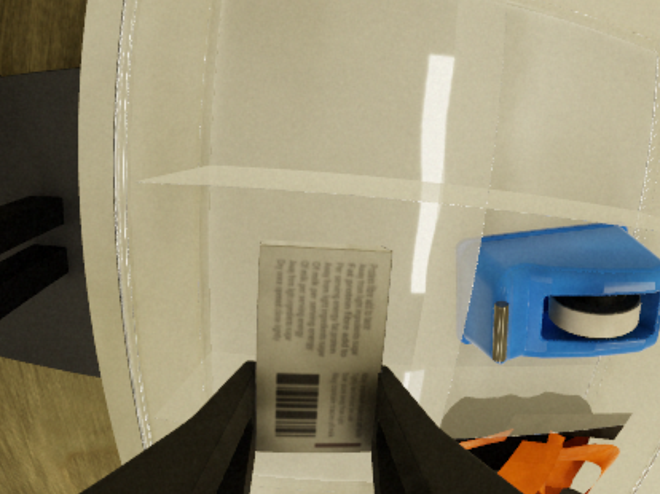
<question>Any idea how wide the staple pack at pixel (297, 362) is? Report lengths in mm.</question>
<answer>Approx. 30 millimeters.</answer>
